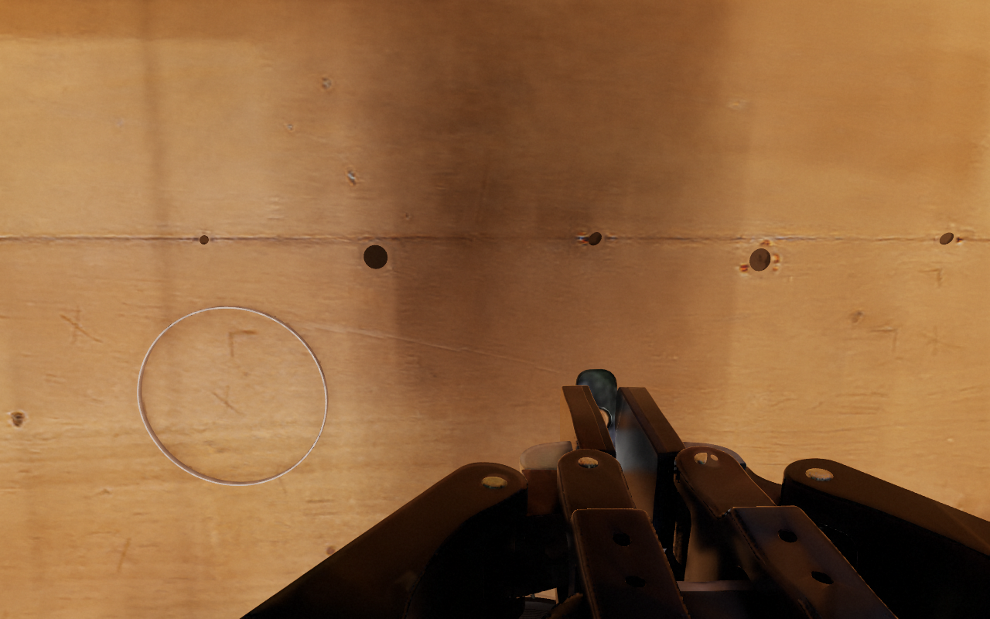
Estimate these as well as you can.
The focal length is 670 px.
How far am I from the thin band, measured at the fingertips? I need it in inches.
Answer:
7.6 in
